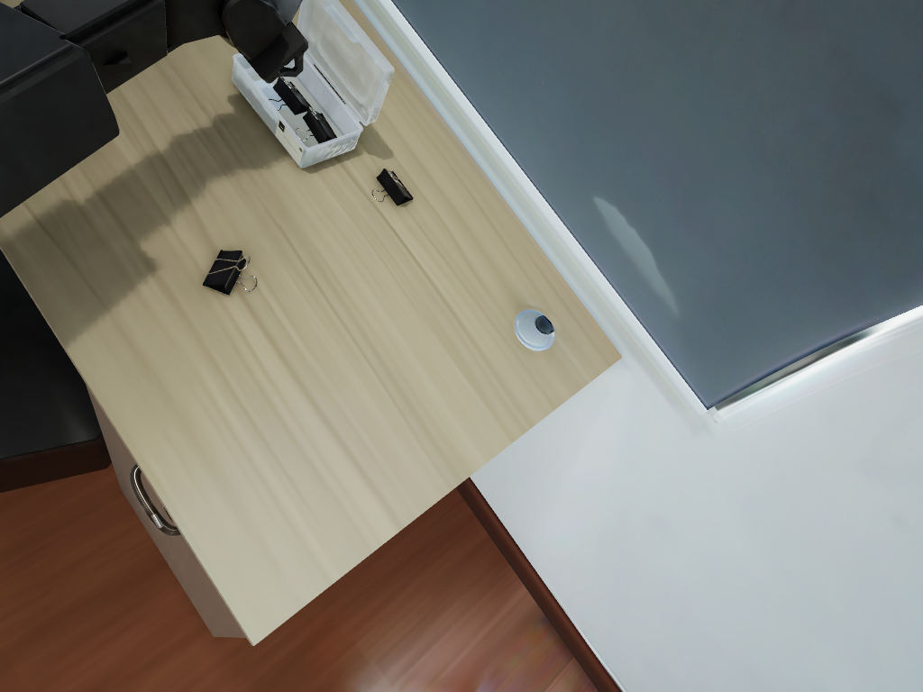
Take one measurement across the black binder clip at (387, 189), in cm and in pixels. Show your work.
True size ≈ 5.0 cm
Opposite edges: (377, 176), (399, 205)
Size in pixels = √((399 - 377)² + (205 - 176)²) = 36 px
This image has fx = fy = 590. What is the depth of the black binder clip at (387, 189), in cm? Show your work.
Distance = focal length × true size / size in pixels = 590 × 5.0 / 36 = 81.9 cm
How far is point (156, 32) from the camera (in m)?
0.53
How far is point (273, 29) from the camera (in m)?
0.63
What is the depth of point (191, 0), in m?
0.54
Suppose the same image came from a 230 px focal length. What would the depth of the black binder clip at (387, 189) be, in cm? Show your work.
Distance = focal length × true size / size in pixels = 230 × 5.0 / 36 = 31.9 cm
